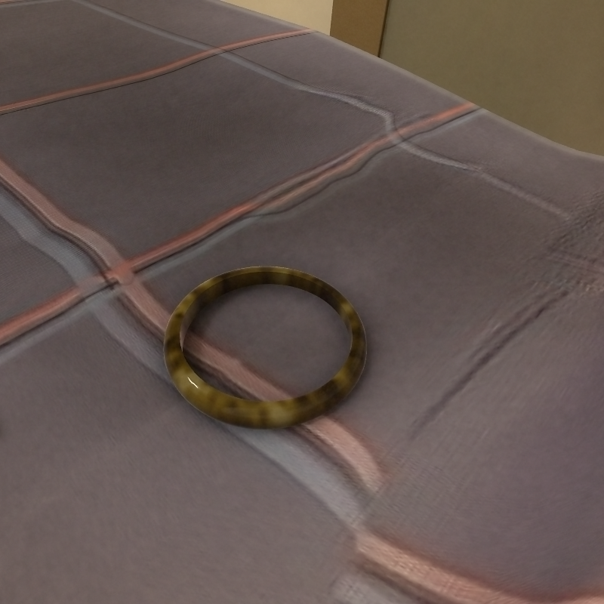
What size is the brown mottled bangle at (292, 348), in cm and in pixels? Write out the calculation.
Actual size ≈ 6.2 cm
Edges: (163, 348), (366, 348)
Size in pixels = 366 - 163 = 203 px
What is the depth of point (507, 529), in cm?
11.6
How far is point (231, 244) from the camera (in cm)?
18.7
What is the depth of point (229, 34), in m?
0.363
